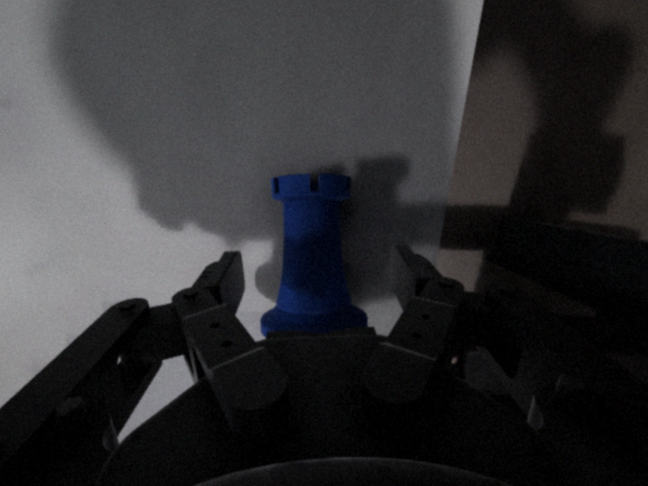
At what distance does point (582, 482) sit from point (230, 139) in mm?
188

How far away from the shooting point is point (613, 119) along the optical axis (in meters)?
0.931

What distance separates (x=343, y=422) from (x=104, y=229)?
18.8cm

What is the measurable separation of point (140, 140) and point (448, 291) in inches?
7.05

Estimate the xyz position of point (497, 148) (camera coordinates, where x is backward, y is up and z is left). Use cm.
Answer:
(-93.3, 27.8, -50.9)

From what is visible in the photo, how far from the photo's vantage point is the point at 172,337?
0.344ft

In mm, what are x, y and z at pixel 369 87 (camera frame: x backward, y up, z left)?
(-178, 88, -25)

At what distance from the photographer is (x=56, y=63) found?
0.553 ft

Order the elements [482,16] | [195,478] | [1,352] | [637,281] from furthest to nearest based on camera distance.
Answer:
[482,16] → [637,281] → [1,352] → [195,478]

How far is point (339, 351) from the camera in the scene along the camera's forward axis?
0.082 meters

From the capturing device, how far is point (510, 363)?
10.2cm

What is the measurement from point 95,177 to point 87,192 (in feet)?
0.034

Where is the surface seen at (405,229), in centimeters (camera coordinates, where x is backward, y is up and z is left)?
(-19.4, 0.9, -5.0)

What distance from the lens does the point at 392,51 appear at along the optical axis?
175 millimetres

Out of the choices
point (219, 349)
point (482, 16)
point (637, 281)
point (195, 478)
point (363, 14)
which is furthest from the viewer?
point (482, 16)

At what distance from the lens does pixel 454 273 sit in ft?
3.284

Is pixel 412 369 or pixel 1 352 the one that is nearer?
pixel 412 369

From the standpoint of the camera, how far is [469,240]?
98.2 cm

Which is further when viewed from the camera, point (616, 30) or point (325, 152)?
point (616, 30)

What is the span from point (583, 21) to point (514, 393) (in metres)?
1.219

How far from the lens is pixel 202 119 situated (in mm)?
177

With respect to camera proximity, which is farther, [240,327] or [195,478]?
[240,327]

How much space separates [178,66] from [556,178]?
111.0cm
